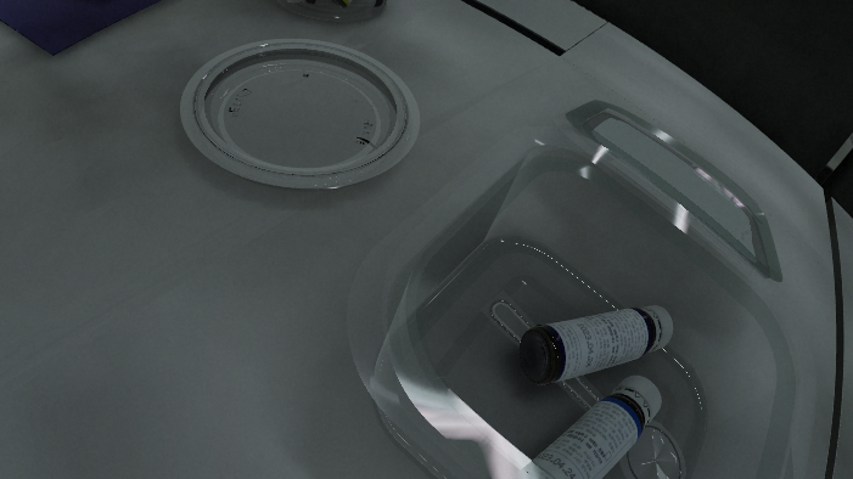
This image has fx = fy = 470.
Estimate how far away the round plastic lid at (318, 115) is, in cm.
26.0
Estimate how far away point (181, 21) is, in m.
0.322
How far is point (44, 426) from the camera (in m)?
0.135
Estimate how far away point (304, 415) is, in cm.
16.0
